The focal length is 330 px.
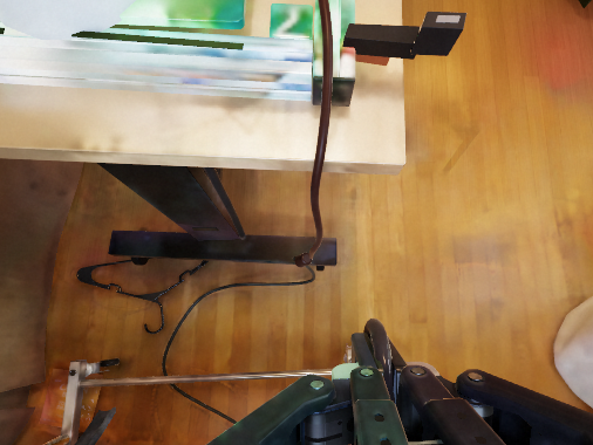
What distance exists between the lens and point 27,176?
934 mm

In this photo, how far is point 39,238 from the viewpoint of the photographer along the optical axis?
0.981 metres

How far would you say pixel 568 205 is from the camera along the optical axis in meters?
1.049

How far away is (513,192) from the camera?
1.067 meters

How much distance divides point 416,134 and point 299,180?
1.435 ft

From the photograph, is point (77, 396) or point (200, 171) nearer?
point (200, 171)

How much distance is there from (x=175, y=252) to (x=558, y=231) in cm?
118.7

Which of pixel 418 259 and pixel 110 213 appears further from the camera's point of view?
pixel 110 213

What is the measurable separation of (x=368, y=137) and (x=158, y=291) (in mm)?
883

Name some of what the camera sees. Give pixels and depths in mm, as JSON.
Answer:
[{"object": "clothes rack", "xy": [68, 422], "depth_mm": 811}, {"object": "hanger", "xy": [86, 275], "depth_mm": 1026}]

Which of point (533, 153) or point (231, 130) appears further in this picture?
point (533, 153)

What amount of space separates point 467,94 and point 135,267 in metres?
1.252

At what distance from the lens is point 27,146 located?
0.333 meters

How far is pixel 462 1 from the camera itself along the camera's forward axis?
4.245 feet

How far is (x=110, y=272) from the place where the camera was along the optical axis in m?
1.031

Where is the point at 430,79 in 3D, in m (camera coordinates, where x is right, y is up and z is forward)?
(0.486, 0.504, 1.200)

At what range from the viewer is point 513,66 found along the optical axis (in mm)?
1208

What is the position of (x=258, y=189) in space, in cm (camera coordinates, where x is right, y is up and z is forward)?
(-11.6, 10.0, 109.6)
